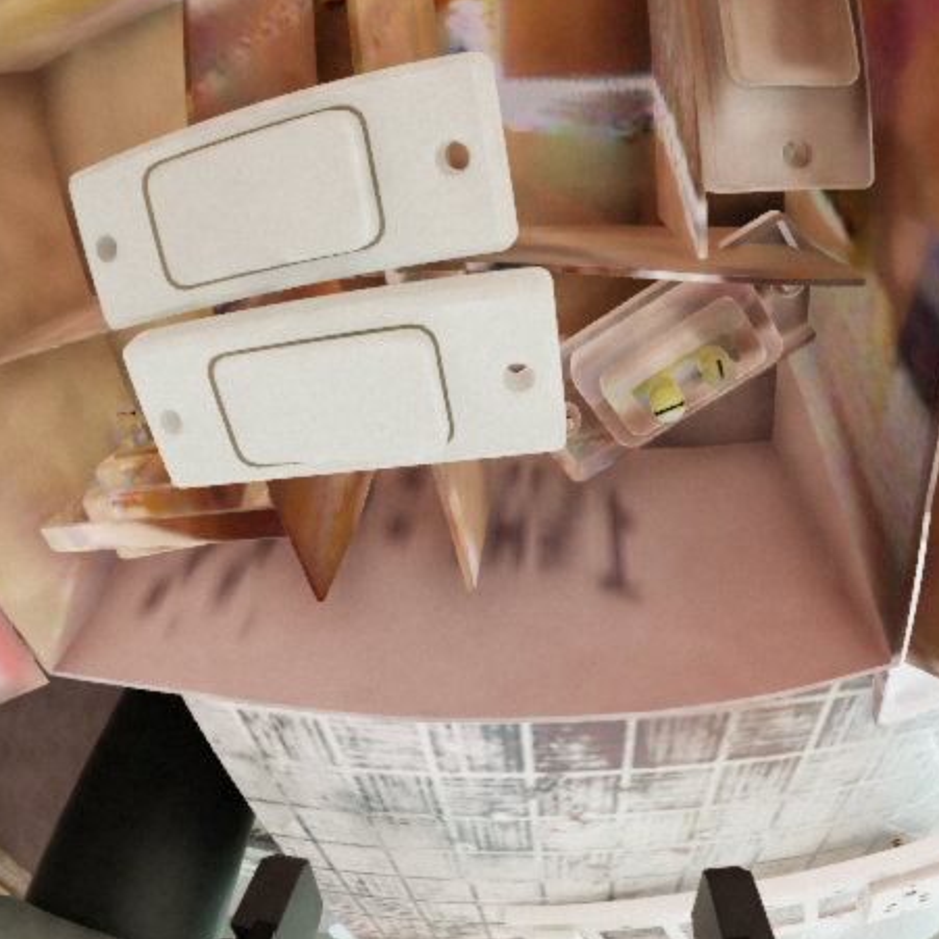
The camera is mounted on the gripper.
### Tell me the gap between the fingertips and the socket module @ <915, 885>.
253 mm

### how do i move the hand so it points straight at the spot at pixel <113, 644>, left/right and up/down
76 mm to the left / 40 mm up

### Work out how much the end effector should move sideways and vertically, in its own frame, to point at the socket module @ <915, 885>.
180 mm to the right / 152 mm down

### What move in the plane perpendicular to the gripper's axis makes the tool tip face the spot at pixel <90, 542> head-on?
76 mm to the left / 61 mm up

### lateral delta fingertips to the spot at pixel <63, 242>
98 mm to the left

